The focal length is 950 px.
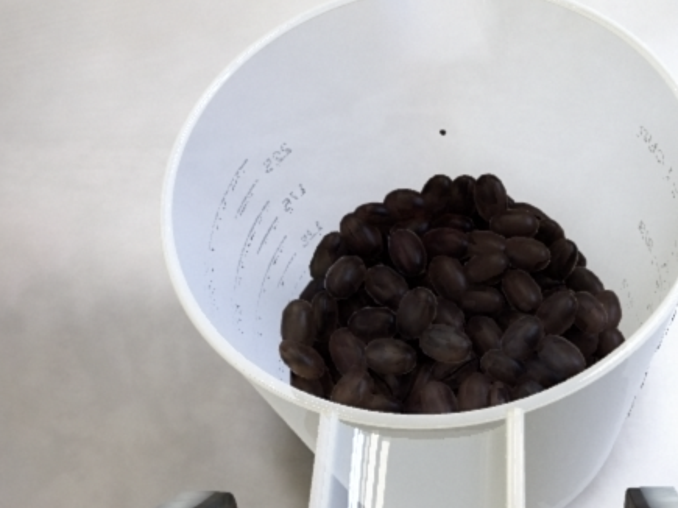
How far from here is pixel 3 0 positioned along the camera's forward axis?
31.0 centimetres

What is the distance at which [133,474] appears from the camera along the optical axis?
0.22 meters

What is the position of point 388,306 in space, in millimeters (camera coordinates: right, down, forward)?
(10, 11, 193)

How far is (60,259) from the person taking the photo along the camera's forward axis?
253 millimetres

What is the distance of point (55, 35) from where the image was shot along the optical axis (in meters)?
0.30

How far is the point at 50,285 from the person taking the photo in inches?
9.81

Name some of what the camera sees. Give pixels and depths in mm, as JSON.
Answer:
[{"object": "beans", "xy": [502, 282], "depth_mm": 194}, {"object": "measuring jug", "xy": [421, 108], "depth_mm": 189}]

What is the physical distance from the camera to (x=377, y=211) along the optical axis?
201mm

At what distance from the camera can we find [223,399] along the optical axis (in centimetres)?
22.4

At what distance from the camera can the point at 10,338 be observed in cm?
24.3
